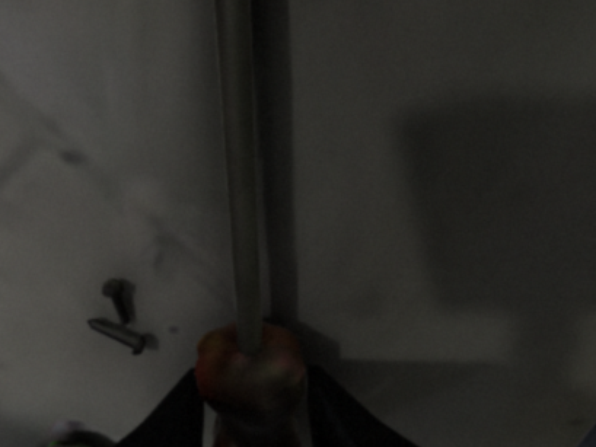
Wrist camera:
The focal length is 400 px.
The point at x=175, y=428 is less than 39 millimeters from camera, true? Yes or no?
No.
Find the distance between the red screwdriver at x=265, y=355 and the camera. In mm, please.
89
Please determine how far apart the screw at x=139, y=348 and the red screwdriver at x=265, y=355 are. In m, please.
0.036
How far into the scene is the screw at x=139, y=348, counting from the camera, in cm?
10.0
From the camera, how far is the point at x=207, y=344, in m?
0.093
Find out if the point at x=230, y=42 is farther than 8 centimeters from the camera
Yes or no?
No.
